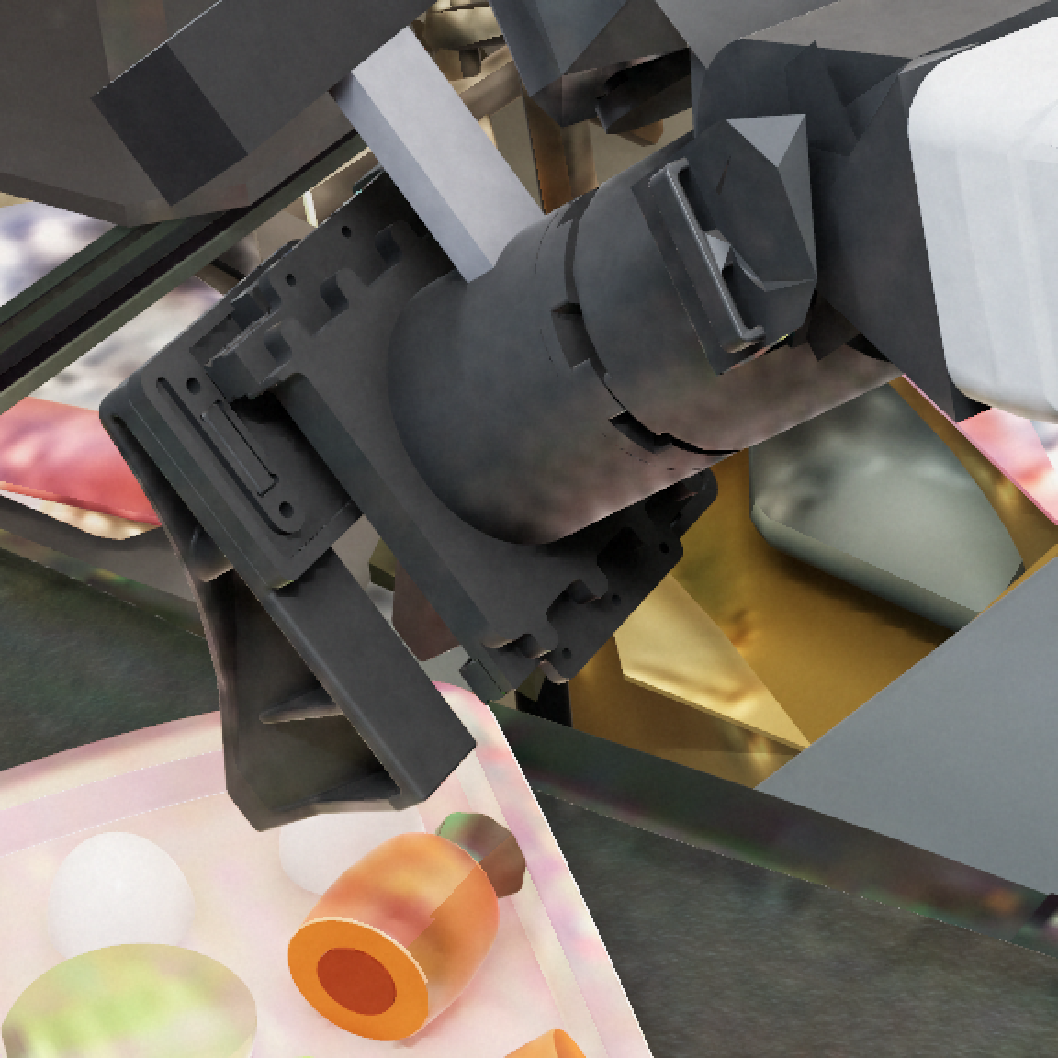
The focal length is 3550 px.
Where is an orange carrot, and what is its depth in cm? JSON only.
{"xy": [414, 908], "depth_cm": 79.0}
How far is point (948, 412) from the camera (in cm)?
54.7
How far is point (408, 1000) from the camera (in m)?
0.793
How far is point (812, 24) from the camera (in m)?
0.562
